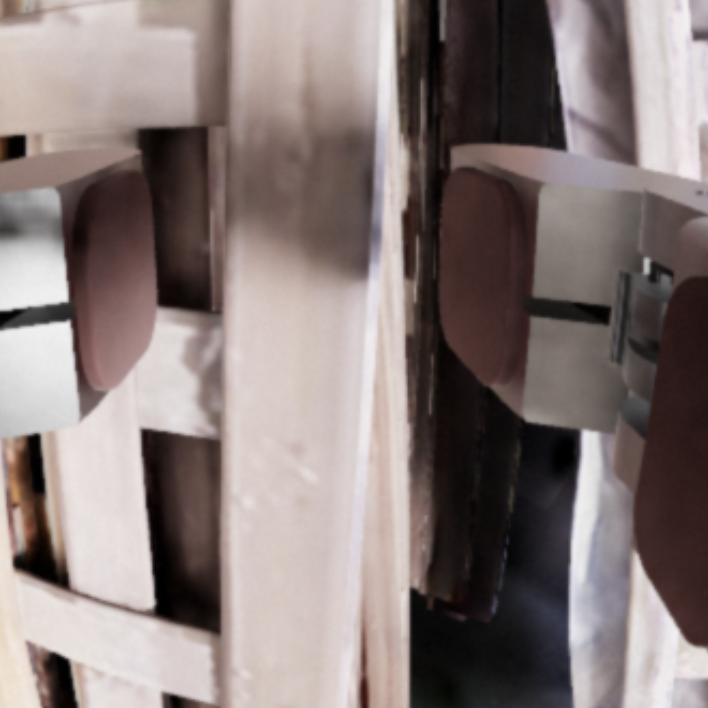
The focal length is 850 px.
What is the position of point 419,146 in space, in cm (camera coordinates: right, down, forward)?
(3.4, -10.3, 41.9)

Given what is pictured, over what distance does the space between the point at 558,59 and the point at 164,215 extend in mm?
192

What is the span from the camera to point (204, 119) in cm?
17.3

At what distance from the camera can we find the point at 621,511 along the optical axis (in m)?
0.373

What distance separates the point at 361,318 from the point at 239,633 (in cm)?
8.6

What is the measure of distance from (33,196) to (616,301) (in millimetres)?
75

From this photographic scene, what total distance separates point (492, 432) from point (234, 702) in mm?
328

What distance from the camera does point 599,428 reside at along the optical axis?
0.113 metres

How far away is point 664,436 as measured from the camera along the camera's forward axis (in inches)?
2.96

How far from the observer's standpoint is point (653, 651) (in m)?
0.372

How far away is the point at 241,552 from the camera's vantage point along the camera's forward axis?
19.4 cm

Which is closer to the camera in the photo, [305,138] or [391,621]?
[305,138]

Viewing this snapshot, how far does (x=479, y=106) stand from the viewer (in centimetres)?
43.6

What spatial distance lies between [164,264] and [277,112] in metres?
0.066

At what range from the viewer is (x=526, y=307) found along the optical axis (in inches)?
4.53

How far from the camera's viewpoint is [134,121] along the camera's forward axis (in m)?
0.177

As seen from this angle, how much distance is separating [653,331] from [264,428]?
0.105 meters

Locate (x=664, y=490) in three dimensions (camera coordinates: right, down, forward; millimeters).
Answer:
(29, 12, 75)

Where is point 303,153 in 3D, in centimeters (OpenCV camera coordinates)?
(-1.0, -3.9, 16.5)
